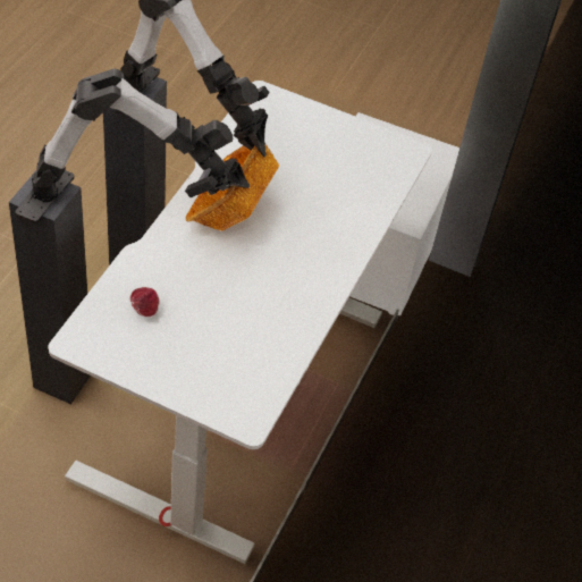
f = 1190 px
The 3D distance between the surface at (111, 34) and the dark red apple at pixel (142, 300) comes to 7.5 feet.
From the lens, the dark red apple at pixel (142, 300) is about 9.9 feet away.
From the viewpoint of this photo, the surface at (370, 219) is 11.1 feet away.
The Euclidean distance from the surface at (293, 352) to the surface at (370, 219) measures 1.7 feet.
